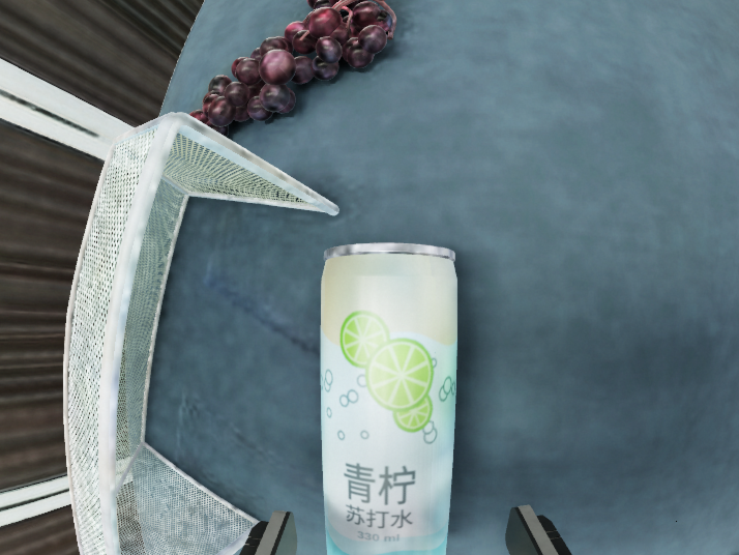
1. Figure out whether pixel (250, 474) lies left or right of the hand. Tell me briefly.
To center on pixel (250, 474), the arm must translate left.
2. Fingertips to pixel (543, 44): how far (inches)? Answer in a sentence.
The gap between the jaw tips and pixel (543, 44) is about 10.0 inches.
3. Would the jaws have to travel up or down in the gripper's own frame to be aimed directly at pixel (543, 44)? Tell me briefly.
It's up in the gripper's frame.
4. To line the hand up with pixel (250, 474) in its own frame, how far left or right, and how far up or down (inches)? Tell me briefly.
Shift 3.4 inches to the left and 0.9 inches down.
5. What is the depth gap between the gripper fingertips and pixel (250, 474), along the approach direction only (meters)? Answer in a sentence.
Pixel (250, 474) lies ahead of the gripper tips, along the gripper axis, by 0.062 meters.
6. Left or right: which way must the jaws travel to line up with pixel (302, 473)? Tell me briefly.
Pixel (302, 473) is positioned to the gripper's left.
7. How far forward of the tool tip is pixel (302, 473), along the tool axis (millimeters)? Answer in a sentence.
The remaining forward travel before the fingers are even with pixel (302, 473) is 55 millimeters.
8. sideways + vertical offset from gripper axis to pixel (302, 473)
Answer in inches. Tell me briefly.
It's 2.1 inches to the left and 0.5 inches down.
